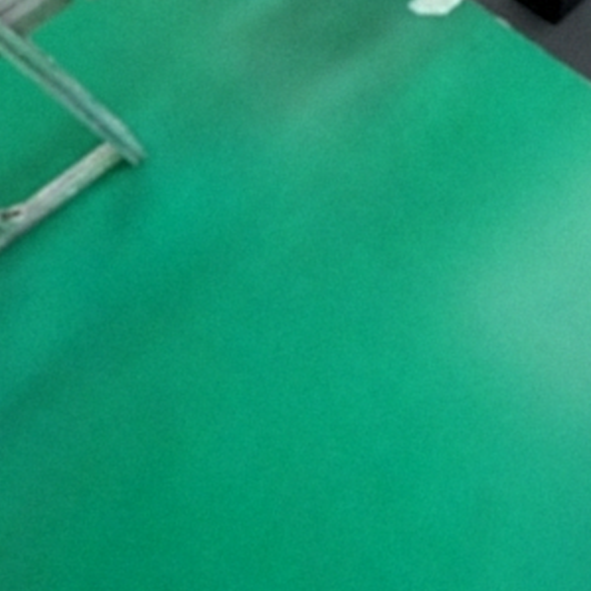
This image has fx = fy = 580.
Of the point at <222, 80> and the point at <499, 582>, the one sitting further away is the point at <222, 80>.
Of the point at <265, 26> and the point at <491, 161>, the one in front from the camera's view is the point at <491, 161>.
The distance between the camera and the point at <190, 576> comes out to 25.3 in.
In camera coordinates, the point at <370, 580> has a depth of 23.3 in.
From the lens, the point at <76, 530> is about 27.0 in away.
